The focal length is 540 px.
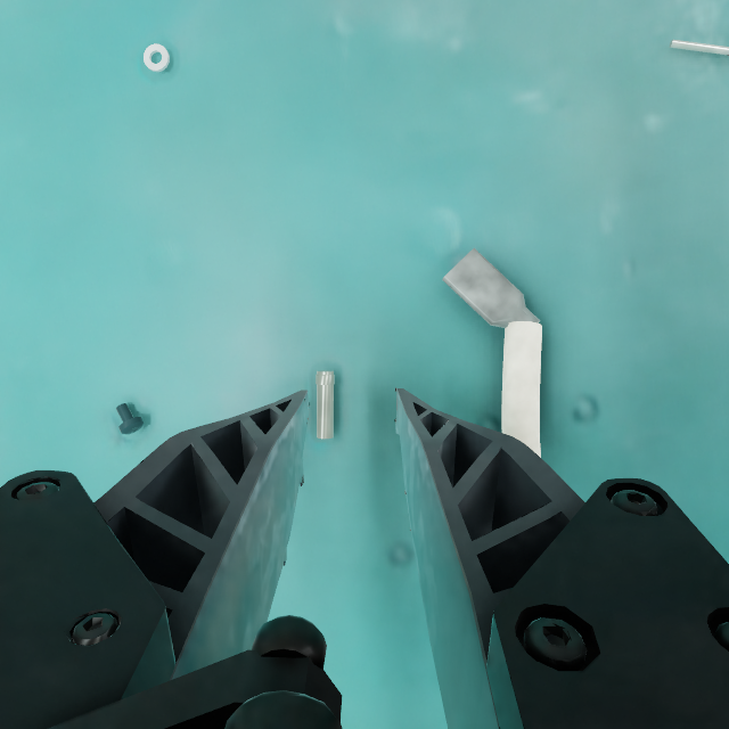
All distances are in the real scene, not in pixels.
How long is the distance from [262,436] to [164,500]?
0.055 feet

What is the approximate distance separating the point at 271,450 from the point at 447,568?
30 millimetres

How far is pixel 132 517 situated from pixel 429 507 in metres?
0.039

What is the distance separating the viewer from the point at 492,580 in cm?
6.2

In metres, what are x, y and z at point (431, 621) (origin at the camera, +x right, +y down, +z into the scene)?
(0.009, 0.035, 0.074)

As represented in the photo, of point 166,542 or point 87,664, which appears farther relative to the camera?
point 166,542

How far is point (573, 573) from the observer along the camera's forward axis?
0.153 feet

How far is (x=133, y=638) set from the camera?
0.040 metres

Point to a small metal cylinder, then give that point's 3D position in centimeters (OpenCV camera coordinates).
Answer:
[324,426], at (-1.1, 1.7, 14.7)

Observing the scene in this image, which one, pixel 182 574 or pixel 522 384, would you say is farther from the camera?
pixel 522 384

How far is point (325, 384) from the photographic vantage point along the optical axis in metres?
0.146

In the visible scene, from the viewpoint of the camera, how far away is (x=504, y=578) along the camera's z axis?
6.3 cm

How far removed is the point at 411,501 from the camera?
9.2 centimetres

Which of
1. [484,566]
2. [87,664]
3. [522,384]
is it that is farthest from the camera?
[522,384]

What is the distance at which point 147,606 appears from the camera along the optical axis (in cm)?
4.3

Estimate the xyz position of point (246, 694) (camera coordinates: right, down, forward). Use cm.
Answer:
(-0.5, 1.5, 2.4)

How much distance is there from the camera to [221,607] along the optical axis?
0.058 meters

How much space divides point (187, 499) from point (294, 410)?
2.6 cm
